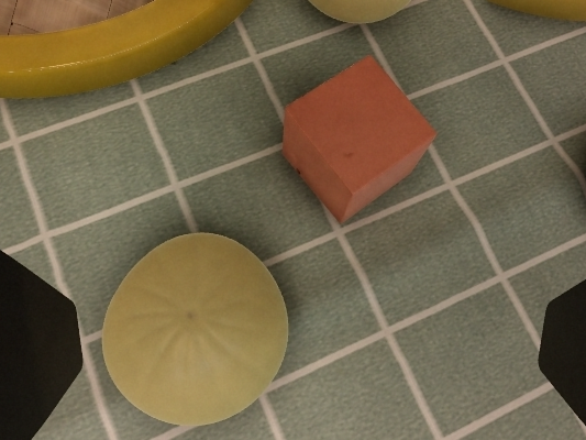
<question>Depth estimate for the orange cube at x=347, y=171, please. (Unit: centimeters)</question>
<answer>15.5 centimetres</answer>
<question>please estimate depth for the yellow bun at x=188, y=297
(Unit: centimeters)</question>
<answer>13.7 centimetres</answer>
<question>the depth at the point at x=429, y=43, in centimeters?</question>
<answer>21.1 centimetres</answer>
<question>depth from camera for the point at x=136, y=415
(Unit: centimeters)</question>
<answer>16.2 centimetres</answer>
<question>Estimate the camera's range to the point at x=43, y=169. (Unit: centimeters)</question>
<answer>18.4 centimetres</answer>
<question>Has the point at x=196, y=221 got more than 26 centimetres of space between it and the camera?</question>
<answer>No</answer>
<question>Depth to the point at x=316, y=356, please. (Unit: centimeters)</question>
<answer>17.2 centimetres</answer>
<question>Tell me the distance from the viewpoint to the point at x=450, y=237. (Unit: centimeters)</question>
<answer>18.5 centimetres</answer>
